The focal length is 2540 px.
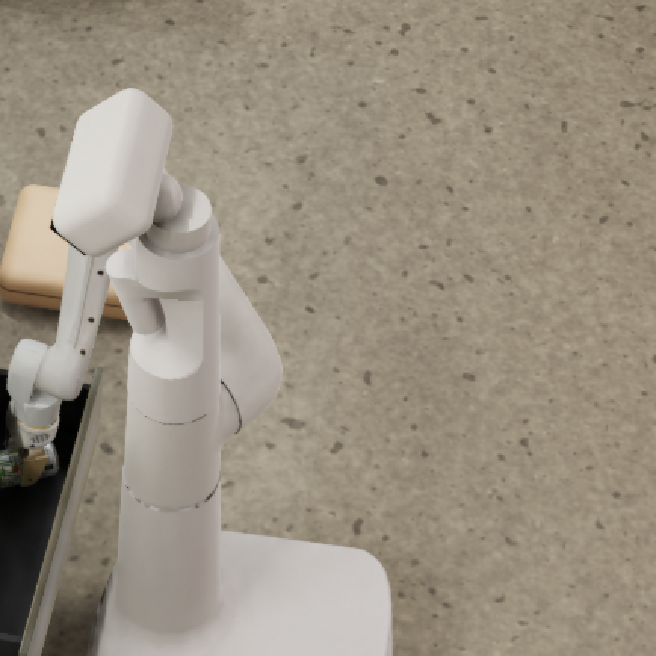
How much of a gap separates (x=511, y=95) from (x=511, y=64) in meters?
0.099

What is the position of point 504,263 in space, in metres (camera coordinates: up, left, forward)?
(0.131, -0.360, 5.204)

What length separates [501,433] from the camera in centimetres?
492.5

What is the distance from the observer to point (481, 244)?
523.3 centimetres

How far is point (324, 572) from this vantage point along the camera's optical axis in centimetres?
438.8

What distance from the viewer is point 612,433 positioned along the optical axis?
4951mm

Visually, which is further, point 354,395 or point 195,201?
point 354,395

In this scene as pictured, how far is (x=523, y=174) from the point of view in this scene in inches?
211.39

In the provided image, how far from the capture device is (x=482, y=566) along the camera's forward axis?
4.723 meters

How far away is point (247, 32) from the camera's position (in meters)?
5.568

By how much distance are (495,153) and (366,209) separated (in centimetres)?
33.1

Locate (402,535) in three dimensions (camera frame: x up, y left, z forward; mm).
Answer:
(-387, -139, 4749)

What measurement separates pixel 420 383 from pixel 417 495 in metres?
0.270

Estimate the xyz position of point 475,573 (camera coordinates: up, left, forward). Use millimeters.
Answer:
(-453, -272, 4711)

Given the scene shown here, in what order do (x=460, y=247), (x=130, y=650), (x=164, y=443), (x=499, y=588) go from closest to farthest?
1. (x=164, y=443)
2. (x=130, y=650)
3. (x=499, y=588)
4. (x=460, y=247)

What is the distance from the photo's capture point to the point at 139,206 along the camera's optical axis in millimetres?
3436

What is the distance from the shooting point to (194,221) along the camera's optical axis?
11.617 feet

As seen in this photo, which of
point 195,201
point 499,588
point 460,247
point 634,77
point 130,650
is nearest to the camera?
point 195,201

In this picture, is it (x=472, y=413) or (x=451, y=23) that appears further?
(x=451, y=23)

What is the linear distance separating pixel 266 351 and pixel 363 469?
904mm

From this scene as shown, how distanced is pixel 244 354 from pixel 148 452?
0.219 m

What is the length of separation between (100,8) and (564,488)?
1564 millimetres

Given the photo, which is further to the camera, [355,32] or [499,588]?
[355,32]
